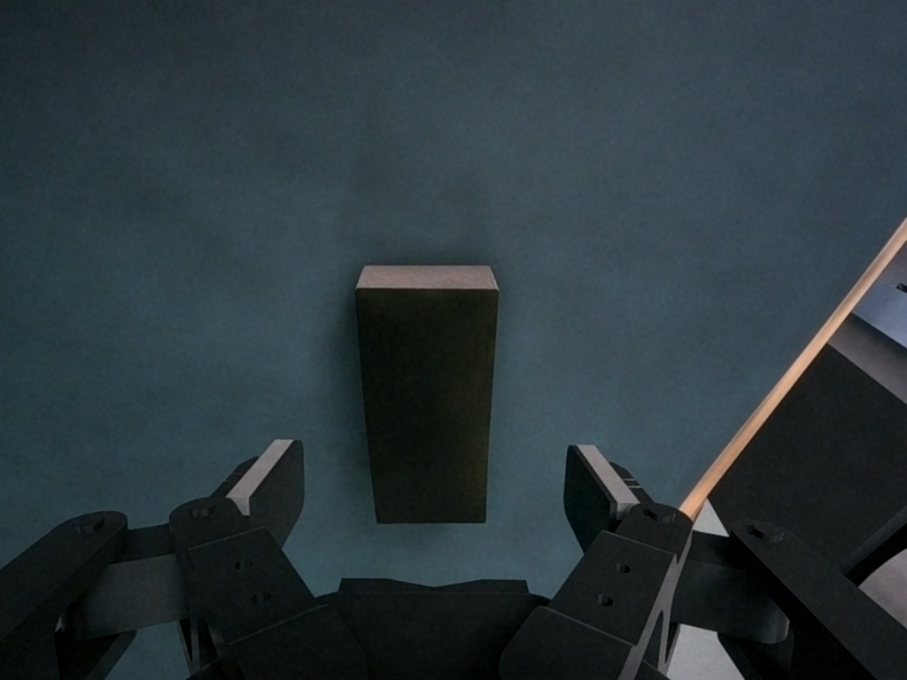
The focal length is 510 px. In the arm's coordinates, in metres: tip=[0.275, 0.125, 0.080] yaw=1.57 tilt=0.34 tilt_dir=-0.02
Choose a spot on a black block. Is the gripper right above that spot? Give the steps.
Black block: pixel (417, 347)
Where the gripper would land: (438, 391)
Gap right in the image ≈ -0.008 m
Gap up in the image ≈ 0.018 m
Image right, in the arm's axes = (cos(yaw), sin(yaw)) = (cos(1.57), sin(1.57)) = (0.001, 1.000)
Image up, in the arm's axes = (-sin(yaw), cos(yaw)) = (-1.000, 0.001)
Move = gap right · image right + gap up · image up = -0.008 · (0.001, 1.000) + 0.018 · (-1.000, 0.001) = (-0.018, -0.008) m
New position = tip + move = (0.275, 0.125) + (-0.018, -0.008) = (0.257, 0.117) m
Length of the move = √((-0.018)² + (-0.008)²) = 0.01970 m
Lined up (within 0.02 m)? 0.01970 < 0.02, so yes
